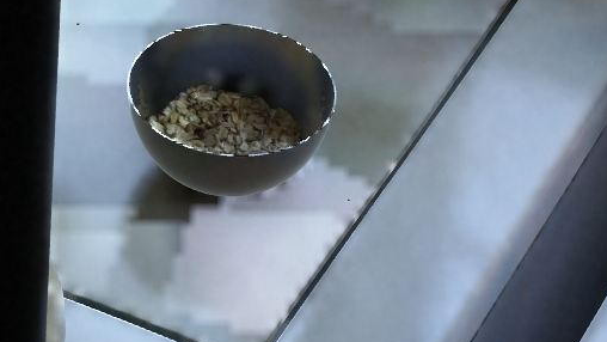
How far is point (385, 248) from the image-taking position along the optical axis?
4.901 feet

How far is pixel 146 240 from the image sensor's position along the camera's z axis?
1.478m

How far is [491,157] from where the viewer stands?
5.131ft

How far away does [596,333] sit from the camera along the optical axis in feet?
4.778

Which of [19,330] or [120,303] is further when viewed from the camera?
[120,303]

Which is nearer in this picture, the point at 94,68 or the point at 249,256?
the point at 249,256

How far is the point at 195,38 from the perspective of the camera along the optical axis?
5.041 ft

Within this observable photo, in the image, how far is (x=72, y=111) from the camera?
1.557 metres

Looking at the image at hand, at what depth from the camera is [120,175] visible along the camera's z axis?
1.518 m

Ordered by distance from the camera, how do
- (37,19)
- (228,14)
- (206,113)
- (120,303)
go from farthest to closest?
1. (228,14)
2. (206,113)
3. (120,303)
4. (37,19)

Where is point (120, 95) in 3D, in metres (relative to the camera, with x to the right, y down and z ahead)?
(-0.111, -0.046, 1.573)

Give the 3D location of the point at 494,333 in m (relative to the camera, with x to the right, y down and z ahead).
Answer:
(0.114, 0.097, 1.553)

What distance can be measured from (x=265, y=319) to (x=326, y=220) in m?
0.092

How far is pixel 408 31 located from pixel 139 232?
262 millimetres

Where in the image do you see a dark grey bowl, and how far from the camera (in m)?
(275, 59), 1.542 m

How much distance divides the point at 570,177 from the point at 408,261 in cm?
17.3

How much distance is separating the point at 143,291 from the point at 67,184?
0.097m

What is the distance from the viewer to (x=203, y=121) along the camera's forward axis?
1.530 meters
